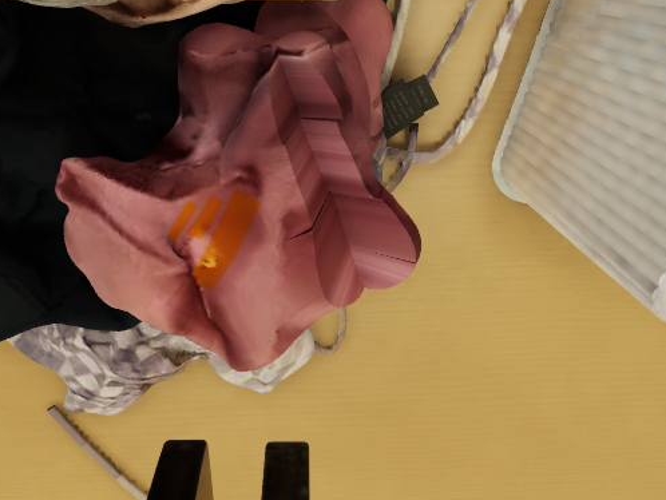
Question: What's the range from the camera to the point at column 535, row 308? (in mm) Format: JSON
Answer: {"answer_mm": 403}

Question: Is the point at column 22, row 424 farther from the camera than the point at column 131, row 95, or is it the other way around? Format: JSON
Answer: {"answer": "point at column 22, row 424"}

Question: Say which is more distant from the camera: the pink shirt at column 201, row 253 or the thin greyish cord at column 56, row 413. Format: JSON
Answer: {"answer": "thin greyish cord"}

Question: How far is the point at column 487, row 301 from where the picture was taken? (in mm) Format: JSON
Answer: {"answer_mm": 399}

